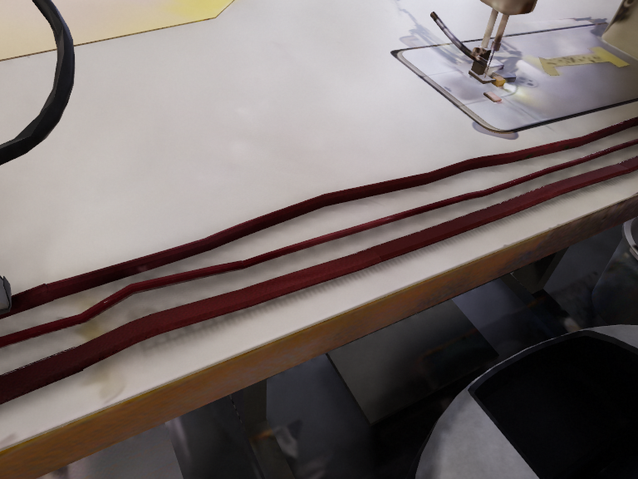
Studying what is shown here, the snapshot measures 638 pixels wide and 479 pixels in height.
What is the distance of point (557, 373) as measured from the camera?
2.633ft

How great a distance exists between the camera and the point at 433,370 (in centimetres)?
100.5

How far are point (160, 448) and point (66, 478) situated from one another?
81 mm

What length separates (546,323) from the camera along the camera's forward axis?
1157 mm

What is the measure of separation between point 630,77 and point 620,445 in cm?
58.7

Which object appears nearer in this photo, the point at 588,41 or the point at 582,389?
the point at 588,41

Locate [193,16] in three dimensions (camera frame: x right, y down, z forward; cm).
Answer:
(-14.0, -25.2, 56.4)

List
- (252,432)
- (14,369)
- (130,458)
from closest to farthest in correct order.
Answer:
1. (14,369)
2. (130,458)
3. (252,432)

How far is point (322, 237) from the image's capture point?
318mm

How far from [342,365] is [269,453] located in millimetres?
224

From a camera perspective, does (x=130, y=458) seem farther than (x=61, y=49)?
Yes

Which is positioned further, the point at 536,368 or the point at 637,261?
the point at 637,261

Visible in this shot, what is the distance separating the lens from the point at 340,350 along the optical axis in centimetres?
102.4

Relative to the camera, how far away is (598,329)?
76.8 centimetres

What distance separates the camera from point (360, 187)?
1.168 ft

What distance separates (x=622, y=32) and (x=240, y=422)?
2.841 feet

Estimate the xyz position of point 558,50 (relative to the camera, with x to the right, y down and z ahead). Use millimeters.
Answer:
(309, -243, 607)

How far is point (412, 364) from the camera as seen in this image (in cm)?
101.2

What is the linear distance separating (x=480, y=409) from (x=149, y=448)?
16.36 inches

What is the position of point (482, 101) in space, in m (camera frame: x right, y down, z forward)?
(0.168, -0.142, 0.489)

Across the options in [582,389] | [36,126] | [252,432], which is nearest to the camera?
[36,126]

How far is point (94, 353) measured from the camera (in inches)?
9.86

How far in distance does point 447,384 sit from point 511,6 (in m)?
0.76
